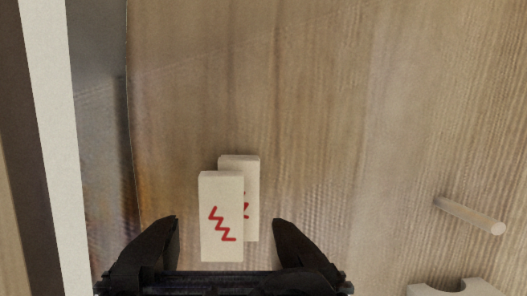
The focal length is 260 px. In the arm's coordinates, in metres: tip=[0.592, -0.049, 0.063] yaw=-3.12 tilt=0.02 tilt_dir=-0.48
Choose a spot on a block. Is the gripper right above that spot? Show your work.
Block: at (222, 217)
Where the gripper would land: (225, 220)
Offset right in the image ≈ -0.003 m
Offset up in the image ≈ 0.002 m
Image right, in the arm's axes = (cos(yaw), sin(yaw)) = (cos(-3.12), sin(-3.12)) = (-1.000, -0.022)
Image up, in the arm's axes = (-sin(yaw), cos(yaw)) = (0.022, -1.000)
Move = offset right * image right + offset up * image up = -0.003 * (-1.000, -0.022) + 0.002 * (0.022, -1.000) = (0.003, -0.002) m
Goal = tip + move = (0.592, -0.049) + (0.003, -0.002) = (0.595, -0.051) m
Length of the move = sqrt(0.003^2 + (-0.002)^2) = 0.004 m
Lined up (within 0.02 m)? 0.004 < 0.02, so yes
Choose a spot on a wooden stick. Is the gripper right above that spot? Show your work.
Wooden stick: at (482, 219)
Where the gripper would land: (225, 220)
Offset right in the image ≈ 0.167 m
Offset up in the image ≈ 0.000 m
Image right, in the arm's axes = (cos(yaw), sin(yaw)) = (cos(-3.12), sin(-3.12)) = (-1.000, -0.022)
Image up, in the arm's axes = (-sin(yaw), cos(yaw)) = (0.022, -1.000)
Move = offset right * image right + offset up * image up = 0.167 * (-1.000, -0.022) + 0.000 * (0.022, -1.000) = (-0.167, -0.004) m
Goal = tip + move = (0.592, -0.049) + (-0.167, -0.004) = (0.425, -0.053) m
Length of the move = sqrt((-0.167)^2 + (-0.004)^2) = 0.167 m
Lined up (within 0.02 m)? 0.167 >= 0.02, so no
